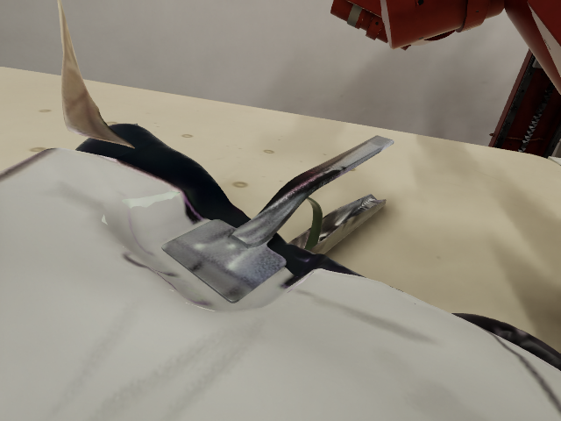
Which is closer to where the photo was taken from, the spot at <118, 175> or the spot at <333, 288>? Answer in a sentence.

It's the spot at <333, 288>.

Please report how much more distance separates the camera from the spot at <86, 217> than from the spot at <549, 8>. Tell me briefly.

Just about 37 mm.

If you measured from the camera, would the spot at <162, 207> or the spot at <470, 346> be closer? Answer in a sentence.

The spot at <470, 346> is closer to the camera.

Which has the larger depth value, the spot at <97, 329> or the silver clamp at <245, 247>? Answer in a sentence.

I think the silver clamp at <245, 247>.

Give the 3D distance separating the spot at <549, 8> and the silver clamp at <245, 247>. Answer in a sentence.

They're about 140 mm apart.

